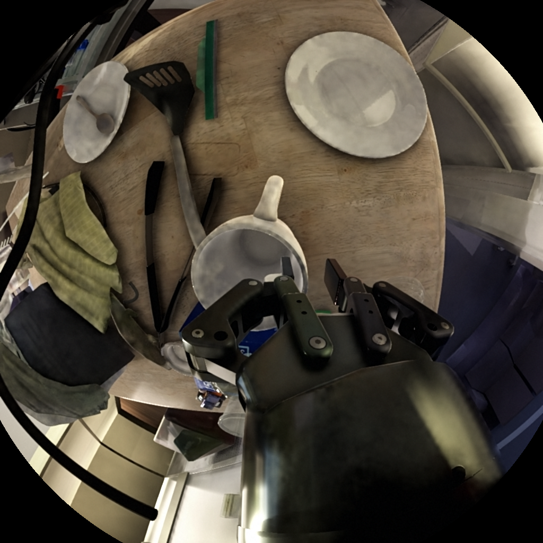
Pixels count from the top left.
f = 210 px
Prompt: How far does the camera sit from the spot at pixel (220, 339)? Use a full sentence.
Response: The distance between the lens and the spot at pixel (220, 339) is 8.4 centimeters.

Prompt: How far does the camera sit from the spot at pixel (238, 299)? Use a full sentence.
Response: The distance between the lens and the spot at pixel (238, 299) is 10.4 centimeters.

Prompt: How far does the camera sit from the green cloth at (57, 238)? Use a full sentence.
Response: The distance between the lens and the green cloth at (57, 238) is 21.6 centimeters.

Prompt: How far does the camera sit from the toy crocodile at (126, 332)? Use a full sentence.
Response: The distance between the lens and the toy crocodile at (126, 332) is 30.8 centimeters.

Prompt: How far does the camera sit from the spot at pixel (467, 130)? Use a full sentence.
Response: The distance between the lens and the spot at pixel (467, 130) is 24.6 centimeters.

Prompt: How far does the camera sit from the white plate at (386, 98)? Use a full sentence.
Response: The distance between the lens and the white plate at (386, 98) is 16.5 centimeters.

